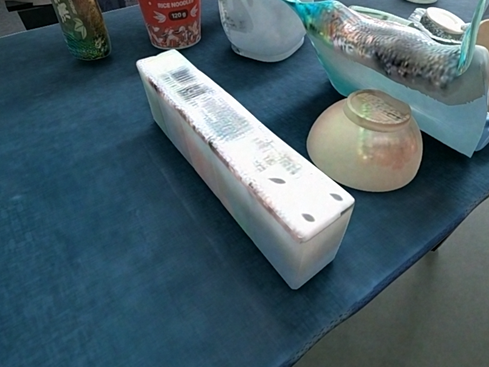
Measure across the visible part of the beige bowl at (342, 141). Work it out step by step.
Real size ≈ 10.7 cm
Edges: (319, 116), (419, 166)
Size in pixels = √((419 − 319)² + (166 − 116)²) = 112 px
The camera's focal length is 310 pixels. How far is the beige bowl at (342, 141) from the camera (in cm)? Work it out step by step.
Depth = focal length × real size / size in pixels = 310 × 10.7 / 112 = 29.6 cm
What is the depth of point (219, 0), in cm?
41.3
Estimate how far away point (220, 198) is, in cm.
27.9
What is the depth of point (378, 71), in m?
0.262
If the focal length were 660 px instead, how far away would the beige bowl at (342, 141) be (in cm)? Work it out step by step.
Depth = focal length × real size / size in pixels = 660 × 10.7 / 112 = 63.1 cm
